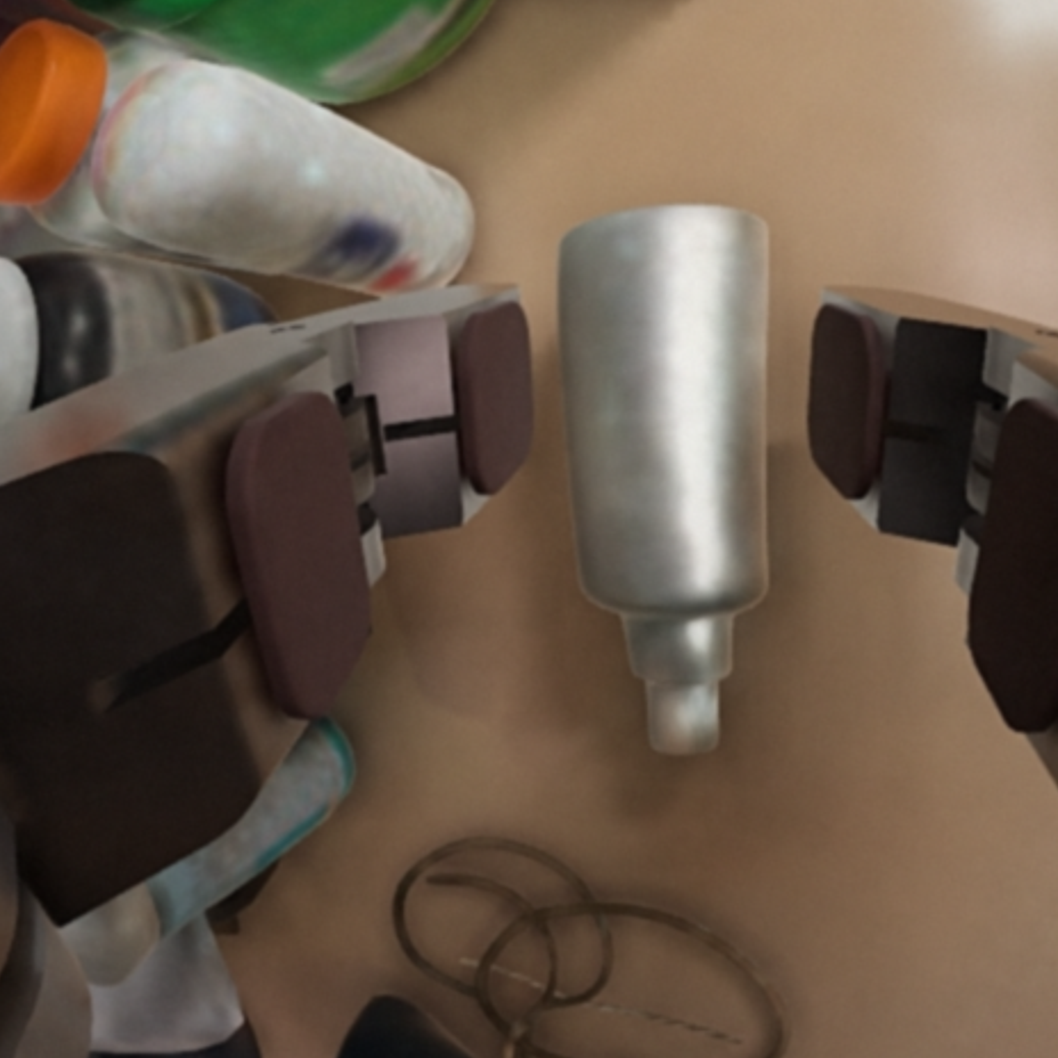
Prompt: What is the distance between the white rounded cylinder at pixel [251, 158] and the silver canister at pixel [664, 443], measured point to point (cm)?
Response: around 9.4 cm

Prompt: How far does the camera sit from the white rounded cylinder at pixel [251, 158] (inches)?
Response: around 4.3 in

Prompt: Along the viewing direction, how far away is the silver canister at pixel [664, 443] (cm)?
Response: around 15.1 cm

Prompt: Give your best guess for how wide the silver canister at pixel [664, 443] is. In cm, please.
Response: around 4.2 cm

